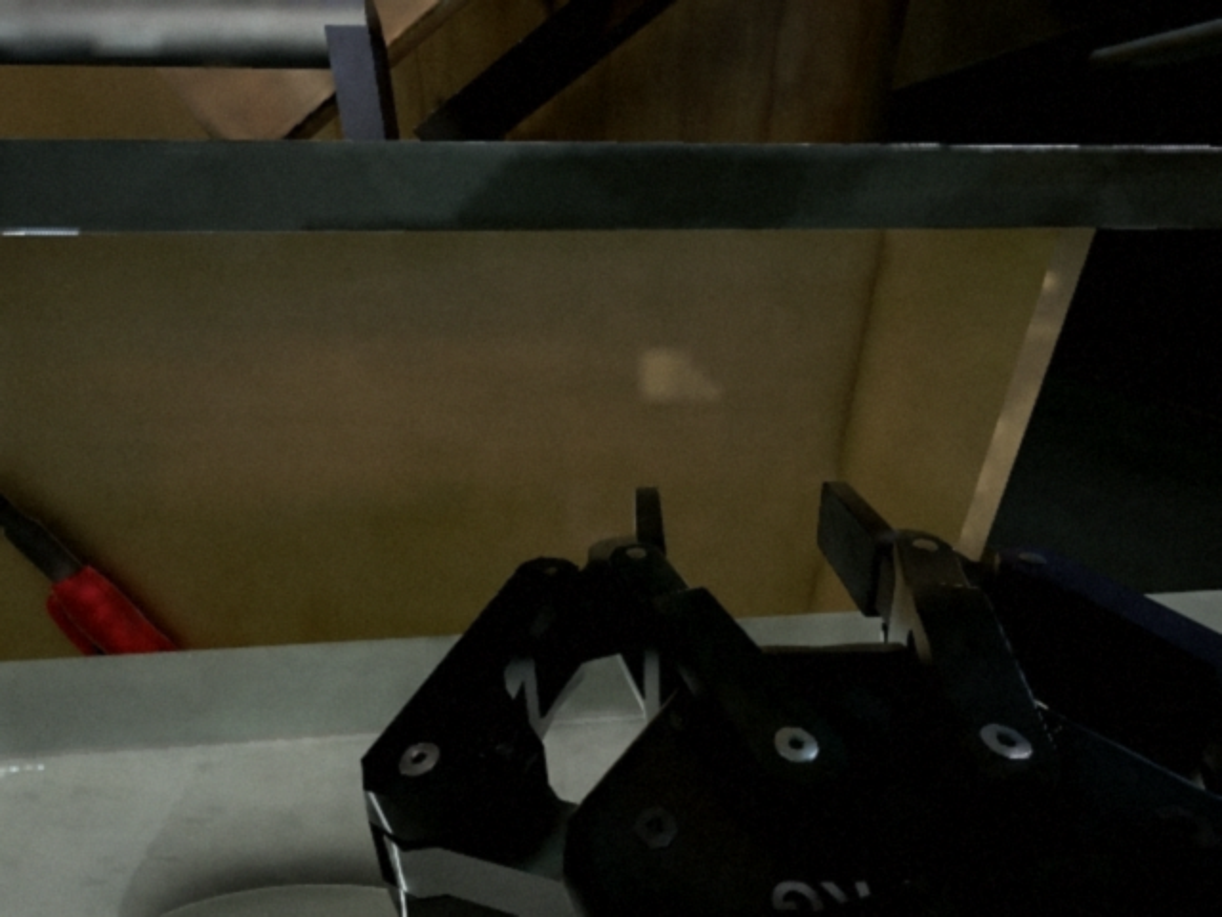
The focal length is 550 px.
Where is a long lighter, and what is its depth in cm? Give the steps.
Position in the image: (94, 616)
Edge pixels: (47, 613), (91, 569)
Apparent size = √((91 - 47)² + (613 - 569)²) = 62 px
Physical size ≈ 3.4 cm
Distance from the camera = focal length × physical size / apparent size = 550 × 3.4 / 62 = 30.2 cm
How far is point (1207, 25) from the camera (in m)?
0.373
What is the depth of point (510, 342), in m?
0.273
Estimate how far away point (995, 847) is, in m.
0.061
